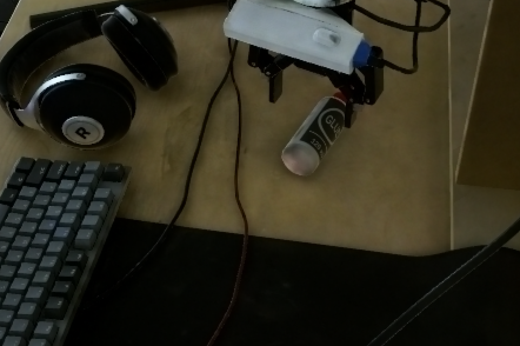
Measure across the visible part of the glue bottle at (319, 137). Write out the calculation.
Real span ≈ 4.2 cm
Edges: (301, 124), (331, 146)
Apparent span = √((331 − 301)² + (146 − 124)²) = 37 px
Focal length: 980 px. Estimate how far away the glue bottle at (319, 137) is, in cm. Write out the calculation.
Distance from the camera = focal length × real span ÷ apparent span = 980 × 4.2 ÷ 37 = 111.2 cm
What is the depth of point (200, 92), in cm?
119.7
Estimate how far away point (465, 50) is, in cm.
123.6
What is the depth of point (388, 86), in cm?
121.0
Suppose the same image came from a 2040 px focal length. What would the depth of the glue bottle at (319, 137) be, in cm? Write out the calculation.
Distance from the camera = focal length × real span ÷ apparent span = 2040 × 4.2 ÷ 37 = 231.6 cm
